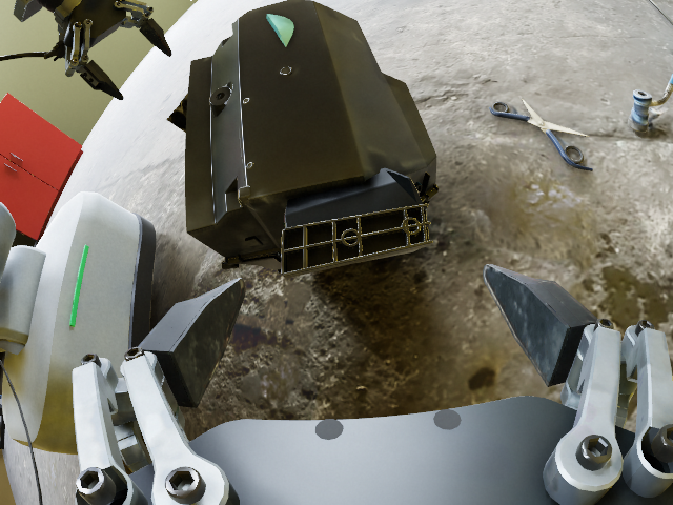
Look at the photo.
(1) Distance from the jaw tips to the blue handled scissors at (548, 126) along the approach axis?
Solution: 297mm
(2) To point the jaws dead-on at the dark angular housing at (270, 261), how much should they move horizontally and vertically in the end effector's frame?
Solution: left: 91mm and down: 80mm
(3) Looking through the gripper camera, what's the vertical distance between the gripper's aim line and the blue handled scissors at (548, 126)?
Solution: up: 93mm
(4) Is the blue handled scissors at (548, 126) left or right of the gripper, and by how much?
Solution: right: 284mm
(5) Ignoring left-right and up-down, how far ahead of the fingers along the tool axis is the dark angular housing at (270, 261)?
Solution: 202mm
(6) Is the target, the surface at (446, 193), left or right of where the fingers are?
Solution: right
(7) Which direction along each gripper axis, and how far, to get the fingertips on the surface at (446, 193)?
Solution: right: 129mm, down: 17mm and forward: 302mm
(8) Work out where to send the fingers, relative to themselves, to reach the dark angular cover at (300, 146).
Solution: left: 38mm, up: 48mm and forward: 89mm
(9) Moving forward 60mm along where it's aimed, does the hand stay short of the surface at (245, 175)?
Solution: yes
